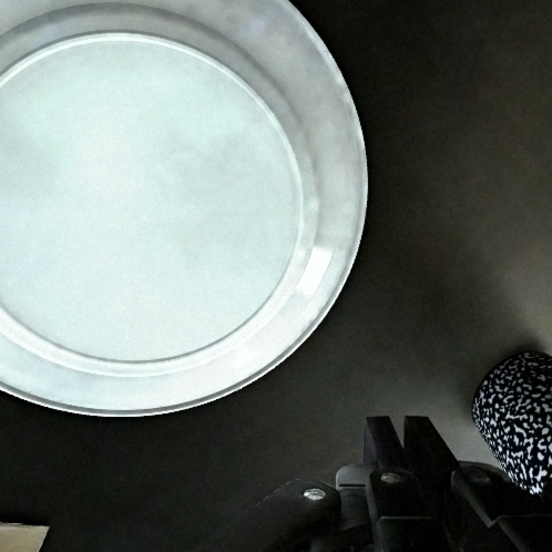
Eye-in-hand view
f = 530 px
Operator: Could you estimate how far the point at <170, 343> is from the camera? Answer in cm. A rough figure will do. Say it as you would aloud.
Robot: Twenty-two centimetres
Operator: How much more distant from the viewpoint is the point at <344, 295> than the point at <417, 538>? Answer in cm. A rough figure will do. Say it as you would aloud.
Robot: Sixteen centimetres
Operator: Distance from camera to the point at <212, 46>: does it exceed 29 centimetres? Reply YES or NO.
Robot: NO
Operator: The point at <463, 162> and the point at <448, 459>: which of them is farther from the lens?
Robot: The point at <463, 162>
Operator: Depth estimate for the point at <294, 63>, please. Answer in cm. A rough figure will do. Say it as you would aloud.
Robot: Twenty centimetres
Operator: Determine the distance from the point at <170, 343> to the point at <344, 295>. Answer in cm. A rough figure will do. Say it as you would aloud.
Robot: Eight centimetres
